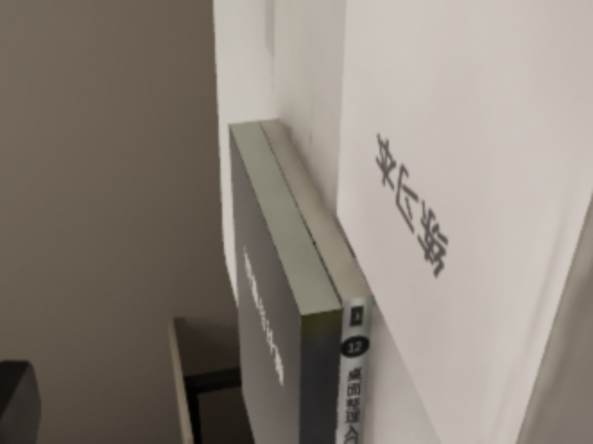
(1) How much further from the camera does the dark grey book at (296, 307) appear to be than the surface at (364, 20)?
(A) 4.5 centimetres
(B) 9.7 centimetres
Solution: (B)
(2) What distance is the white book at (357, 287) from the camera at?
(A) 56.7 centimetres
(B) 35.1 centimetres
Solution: (B)
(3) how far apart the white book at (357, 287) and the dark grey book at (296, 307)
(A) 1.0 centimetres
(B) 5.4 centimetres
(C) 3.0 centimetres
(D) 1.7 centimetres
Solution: (C)
